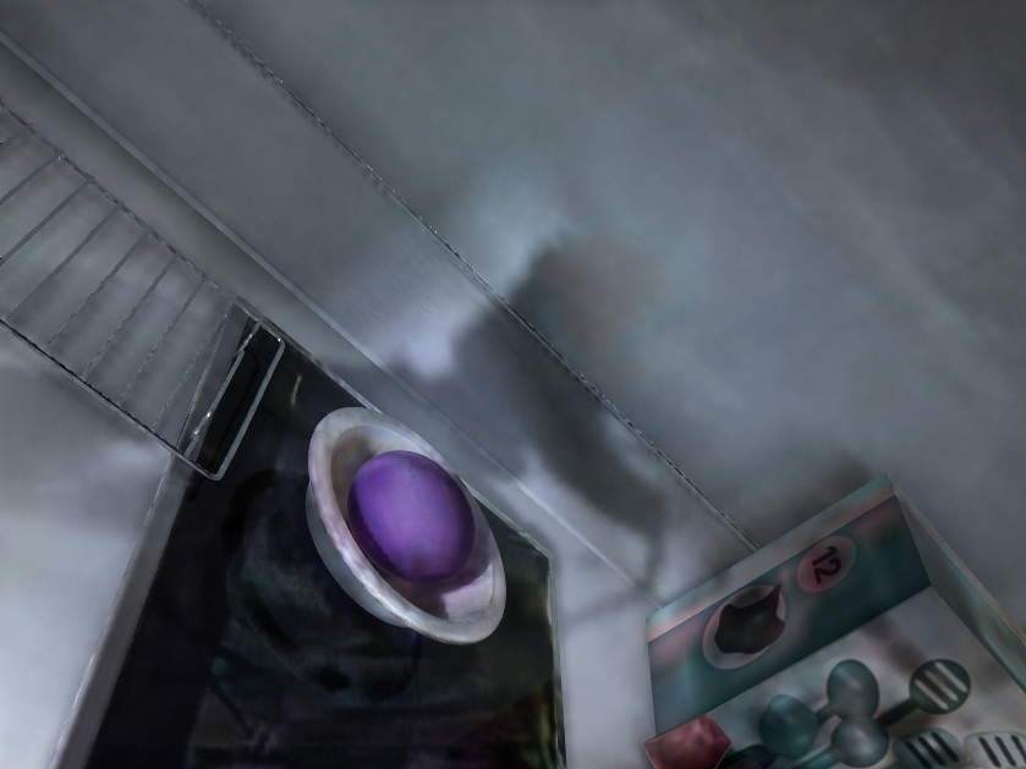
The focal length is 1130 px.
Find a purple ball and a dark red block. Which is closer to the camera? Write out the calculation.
Purple ball: at (394, 522), depth ≈ 63.5 cm
Dark red block: at (682, 759), depth ≈ 80.1 cm
Comparison: 63.5 < 80.1
Closer to the camera: purple ball
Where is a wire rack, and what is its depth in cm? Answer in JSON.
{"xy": [44, 350], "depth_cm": 53.5}
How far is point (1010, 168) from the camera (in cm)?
80.3
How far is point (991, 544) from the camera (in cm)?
101.1
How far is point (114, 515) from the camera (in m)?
0.533
